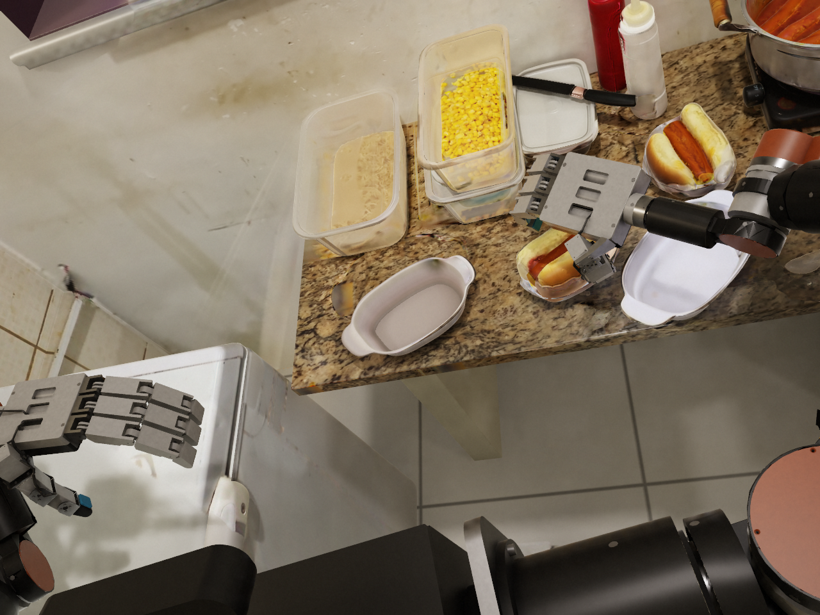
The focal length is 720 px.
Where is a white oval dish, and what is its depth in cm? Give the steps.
Pixel: (404, 313)
Endpoints: (348, 350), (474, 267)
Span in the image = sqrt((474 - 348)^2 + (350 - 267)^2) = 151 px
Physical span ≈ 24.2 cm
Depth = focal length * physical span / span in the image = 720 * 24.2 / 151 = 115.4 cm
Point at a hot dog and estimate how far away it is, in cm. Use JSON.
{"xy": [676, 177], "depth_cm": 108.5}
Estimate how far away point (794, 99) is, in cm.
108.8
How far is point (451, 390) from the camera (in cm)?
161.6
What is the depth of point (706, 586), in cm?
56.8
